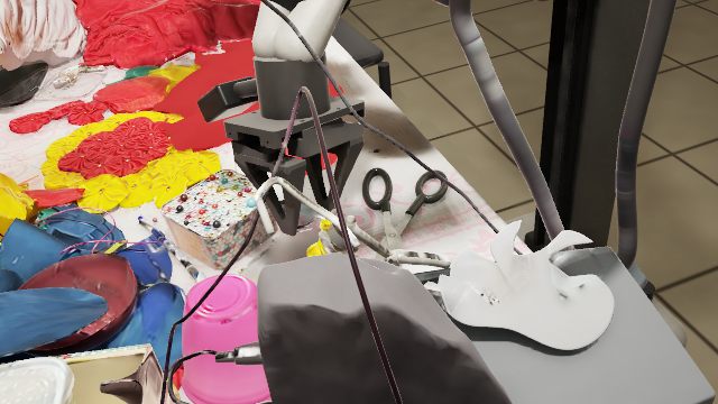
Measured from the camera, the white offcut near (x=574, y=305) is 35.1 cm away.
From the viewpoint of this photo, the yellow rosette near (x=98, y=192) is 73.9 cm away.
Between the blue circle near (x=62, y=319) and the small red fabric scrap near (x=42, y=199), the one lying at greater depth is the small red fabric scrap.
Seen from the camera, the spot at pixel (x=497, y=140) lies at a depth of 219.0 cm.
